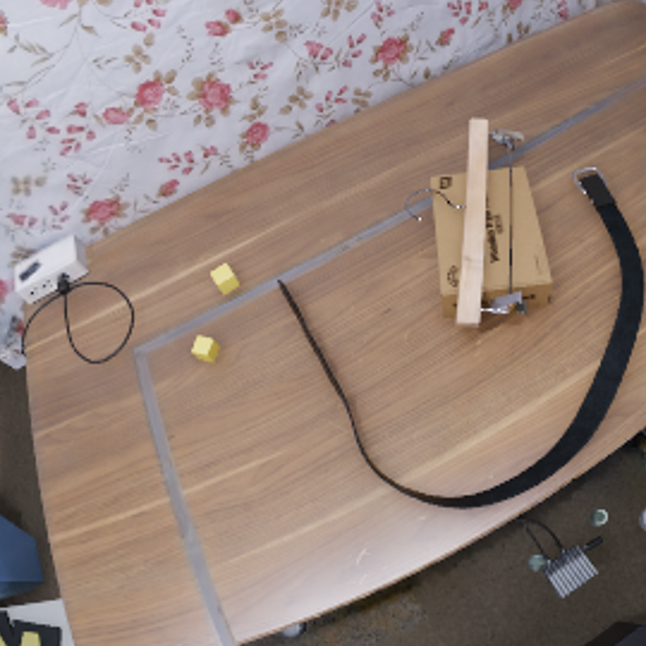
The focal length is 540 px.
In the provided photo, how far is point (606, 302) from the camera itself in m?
0.667

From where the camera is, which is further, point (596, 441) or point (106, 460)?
point (106, 460)

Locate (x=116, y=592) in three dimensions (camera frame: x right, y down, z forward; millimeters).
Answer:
(-266, 368, 633)

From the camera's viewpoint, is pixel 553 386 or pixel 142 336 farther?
pixel 142 336

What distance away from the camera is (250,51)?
2.553 ft

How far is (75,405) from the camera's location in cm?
78.7

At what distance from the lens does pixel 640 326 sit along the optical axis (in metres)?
0.638

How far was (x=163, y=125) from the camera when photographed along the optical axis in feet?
2.689

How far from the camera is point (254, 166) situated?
95.0 centimetres

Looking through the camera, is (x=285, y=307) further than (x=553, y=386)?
Yes

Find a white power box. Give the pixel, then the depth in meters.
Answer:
(72, 266), 0.885 meters

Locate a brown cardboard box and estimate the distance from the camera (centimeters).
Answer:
(522, 221), 68.6 centimeters

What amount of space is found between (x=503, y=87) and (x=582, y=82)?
157mm

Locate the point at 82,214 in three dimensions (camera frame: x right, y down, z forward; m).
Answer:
(-0.431, -0.178, 0.893)

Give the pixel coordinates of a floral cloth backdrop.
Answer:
[92, 68]

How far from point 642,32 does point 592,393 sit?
822mm

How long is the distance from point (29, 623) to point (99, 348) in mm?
930

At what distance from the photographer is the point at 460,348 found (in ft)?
2.281

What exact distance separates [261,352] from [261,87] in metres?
0.441

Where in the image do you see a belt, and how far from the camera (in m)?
[613, 360], 0.621 m

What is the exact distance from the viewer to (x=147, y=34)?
682 mm

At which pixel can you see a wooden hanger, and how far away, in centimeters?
[470,261], 66.3 centimeters
